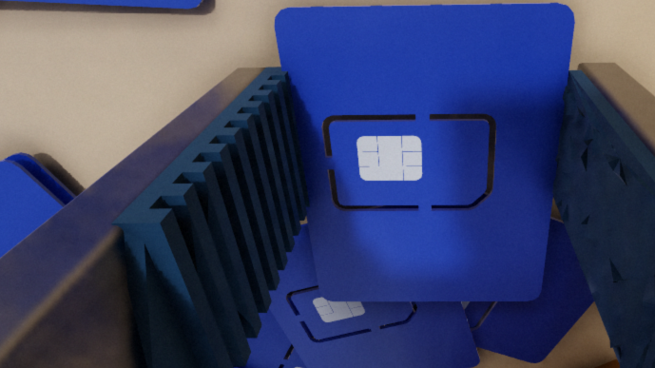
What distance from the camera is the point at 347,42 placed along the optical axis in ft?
0.222

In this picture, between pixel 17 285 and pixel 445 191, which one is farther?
pixel 445 191

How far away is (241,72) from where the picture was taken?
0.074 m

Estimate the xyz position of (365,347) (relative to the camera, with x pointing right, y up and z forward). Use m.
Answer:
(0.011, -0.041, 0.116)

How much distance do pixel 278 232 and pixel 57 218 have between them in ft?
0.093

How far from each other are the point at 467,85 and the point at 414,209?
24mm

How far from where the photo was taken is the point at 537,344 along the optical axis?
10.9 cm

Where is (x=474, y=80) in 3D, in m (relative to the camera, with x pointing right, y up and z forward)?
(0.023, 0.016, 0.066)

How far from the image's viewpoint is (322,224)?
8.5 centimetres

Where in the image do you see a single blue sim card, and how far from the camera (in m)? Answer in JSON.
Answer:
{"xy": [407, 254], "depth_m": 0.084}

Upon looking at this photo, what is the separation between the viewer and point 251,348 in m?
0.123

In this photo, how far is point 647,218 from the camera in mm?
37

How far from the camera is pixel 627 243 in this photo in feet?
0.136

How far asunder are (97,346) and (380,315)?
7.8 cm

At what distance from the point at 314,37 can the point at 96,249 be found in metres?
0.042

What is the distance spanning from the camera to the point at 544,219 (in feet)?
0.243

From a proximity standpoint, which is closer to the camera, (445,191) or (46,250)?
(46,250)
